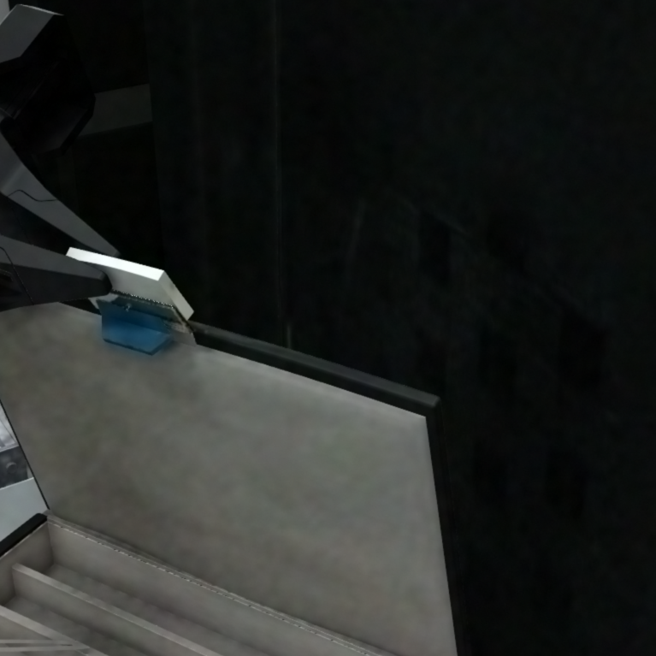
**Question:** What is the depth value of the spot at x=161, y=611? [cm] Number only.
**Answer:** 62.1

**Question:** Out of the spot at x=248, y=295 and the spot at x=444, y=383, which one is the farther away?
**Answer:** spot at x=248, y=295

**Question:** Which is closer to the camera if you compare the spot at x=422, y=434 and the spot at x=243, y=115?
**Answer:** spot at x=422, y=434

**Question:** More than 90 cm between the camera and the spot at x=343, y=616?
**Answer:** no

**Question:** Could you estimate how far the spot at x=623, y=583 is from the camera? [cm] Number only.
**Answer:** 57.4

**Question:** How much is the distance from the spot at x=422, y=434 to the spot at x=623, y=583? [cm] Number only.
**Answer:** 20.1

